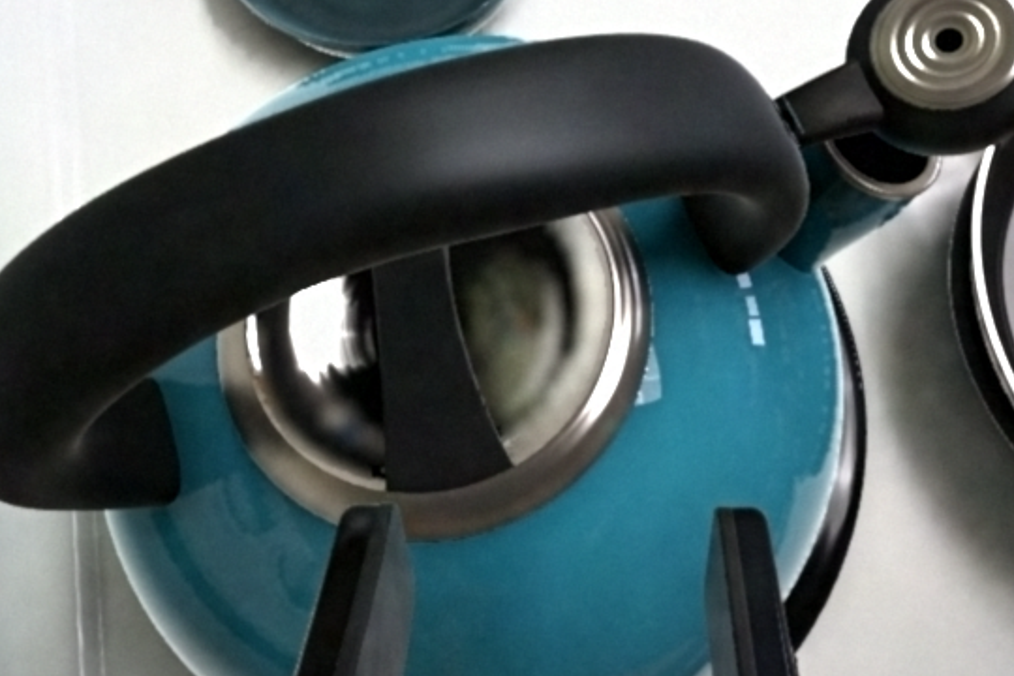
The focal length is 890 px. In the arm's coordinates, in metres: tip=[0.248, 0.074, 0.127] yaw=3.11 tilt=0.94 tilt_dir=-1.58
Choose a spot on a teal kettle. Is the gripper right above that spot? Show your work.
Teal kettle: at (857, 141)
Where the gripper would land: (578, 544)
Gap right in the image ≈ 0.065 m
Gap up in the image ≈ 0.091 m
Image right, in the arm's axes = (cos(yaw), sin(yaw)) = (cos(3.11), sin(3.11)) = (-1.000, 0.032)
Image up, in the arm's axes = (-sin(yaw), cos(yaw)) = (-0.032, -1.000)
Move = gap right × image right + gap up × image up = 0.065 × (-1.000, 0.032) + 0.091 × (-0.032, -1.000) = (-0.068, -0.089) m
Target = tip + move = (0.248, 0.074) + (-0.068, -0.089) = (0.180, -0.015) m
Length of the move = √((-0.068)² + (-0.089)²) = 0.112 m
Lined up (within 0.02 m)? 0.112 ≥ 0.02, so no
